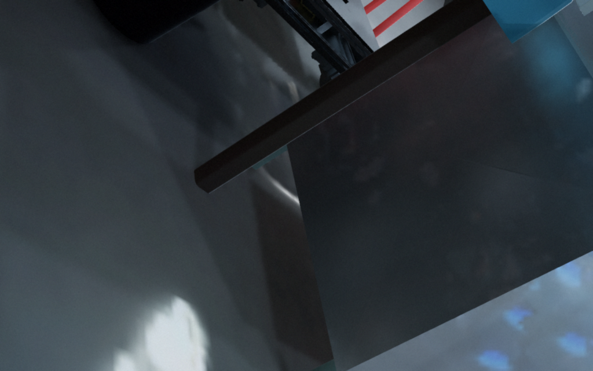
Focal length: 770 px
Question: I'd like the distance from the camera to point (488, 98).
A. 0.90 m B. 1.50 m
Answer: B

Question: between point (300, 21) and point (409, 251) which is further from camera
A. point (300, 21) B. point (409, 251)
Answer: A

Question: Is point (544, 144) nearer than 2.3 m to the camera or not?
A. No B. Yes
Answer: B

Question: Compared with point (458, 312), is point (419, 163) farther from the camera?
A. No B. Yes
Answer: B

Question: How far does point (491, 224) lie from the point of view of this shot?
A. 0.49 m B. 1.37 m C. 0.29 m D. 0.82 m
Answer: B

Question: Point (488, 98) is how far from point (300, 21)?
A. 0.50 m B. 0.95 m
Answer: B

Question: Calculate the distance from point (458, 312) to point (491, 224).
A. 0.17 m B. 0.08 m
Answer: A

